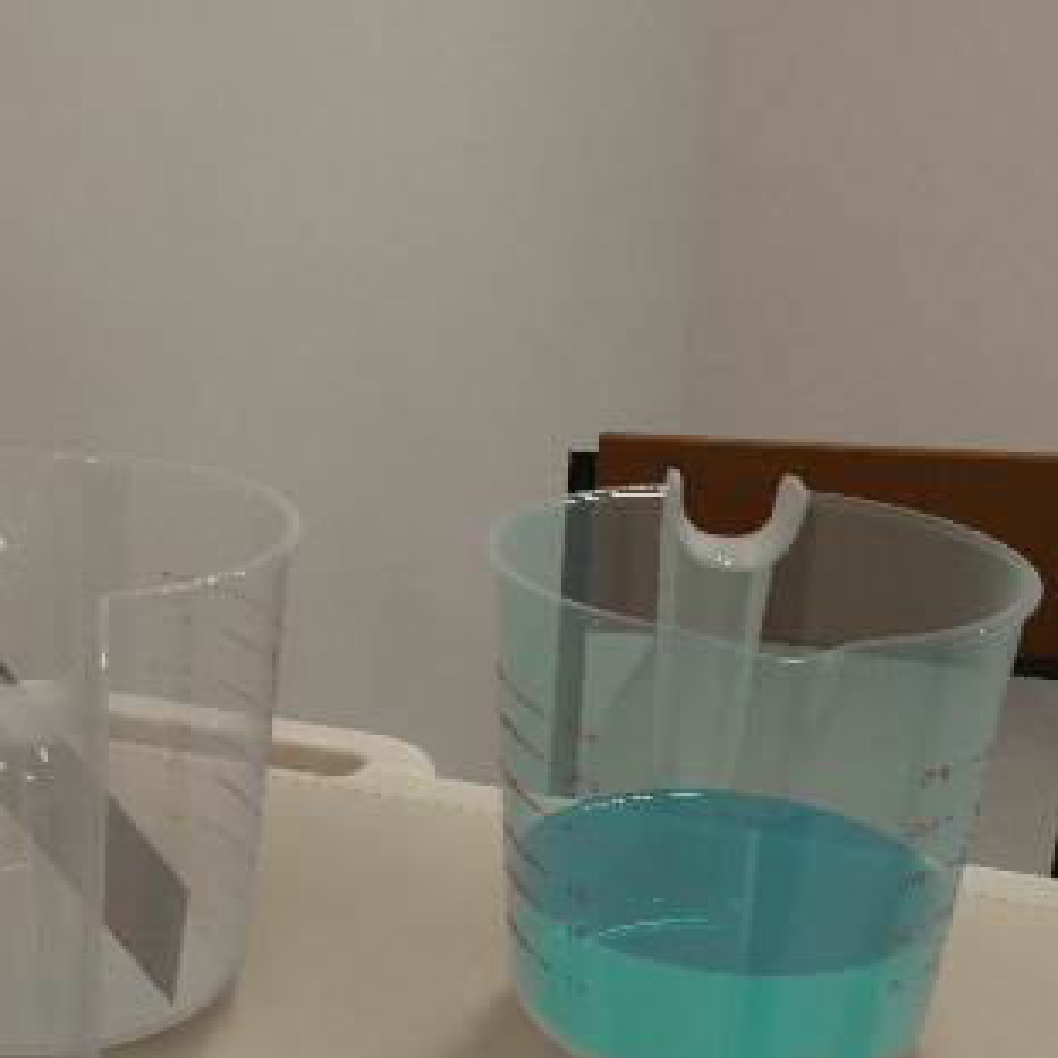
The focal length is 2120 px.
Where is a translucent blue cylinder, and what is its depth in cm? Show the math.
Pixel: (692, 872)
Edge pixels: (500, 722), (969, 849)
Apparent span = sqrt((969 - 500)**2 + (849 - 722)**2) = 486 px
True span ~ 7.9 cm
Depth = focal length * true span / apparent span = 2120 * 7.9 / 486 = 34.5 cm
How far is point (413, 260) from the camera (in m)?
2.07
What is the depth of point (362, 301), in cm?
193.9
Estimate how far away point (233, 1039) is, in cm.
37.1
